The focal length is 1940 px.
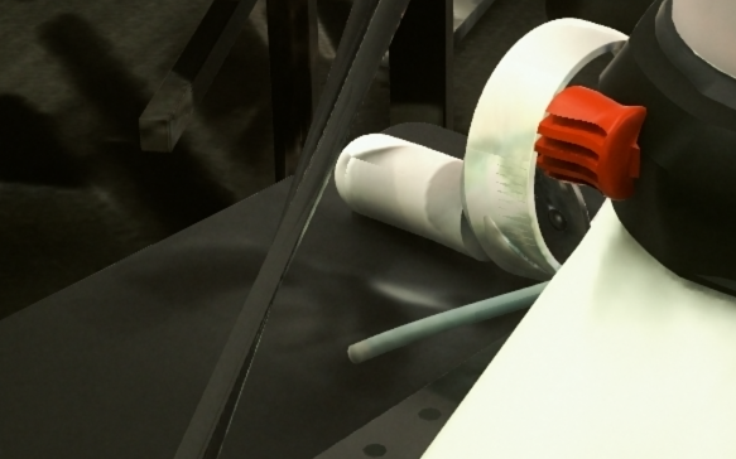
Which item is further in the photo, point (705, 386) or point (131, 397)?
point (131, 397)

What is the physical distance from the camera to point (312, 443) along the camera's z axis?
0.607m

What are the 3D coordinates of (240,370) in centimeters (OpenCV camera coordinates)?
(-2.0, 2.2, 30.7)

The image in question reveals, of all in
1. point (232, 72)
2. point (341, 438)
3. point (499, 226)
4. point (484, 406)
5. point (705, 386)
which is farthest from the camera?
point (232, 72)

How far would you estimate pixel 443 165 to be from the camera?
0.696 m

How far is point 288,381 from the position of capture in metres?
0.640

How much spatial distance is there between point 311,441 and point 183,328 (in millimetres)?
85

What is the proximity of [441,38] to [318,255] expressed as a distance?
0.774 meters

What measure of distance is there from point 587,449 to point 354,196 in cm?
35.1

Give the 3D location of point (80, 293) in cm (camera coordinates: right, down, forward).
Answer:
(-10.3, 2.3, 69.5)

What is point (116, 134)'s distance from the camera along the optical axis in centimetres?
258.2

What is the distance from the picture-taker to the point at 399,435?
590mm

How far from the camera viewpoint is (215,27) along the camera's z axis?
1729 millimetres

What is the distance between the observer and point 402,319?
0.673 m

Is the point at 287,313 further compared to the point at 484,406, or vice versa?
the point at 287,313

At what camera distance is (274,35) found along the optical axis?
6.693 feet

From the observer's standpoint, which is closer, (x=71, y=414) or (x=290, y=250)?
(x=290, y=250)

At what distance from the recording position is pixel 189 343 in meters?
0.662

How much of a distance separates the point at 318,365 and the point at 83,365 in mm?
79

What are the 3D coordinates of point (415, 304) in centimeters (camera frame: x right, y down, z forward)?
(1.7, 2.6, 68.2)

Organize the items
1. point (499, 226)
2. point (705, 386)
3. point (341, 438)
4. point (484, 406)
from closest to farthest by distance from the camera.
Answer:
point (705, 386), point (484, 406), point (341, 438), point (499, 226)

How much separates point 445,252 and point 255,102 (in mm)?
1964

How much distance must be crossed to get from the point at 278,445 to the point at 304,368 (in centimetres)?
4.6
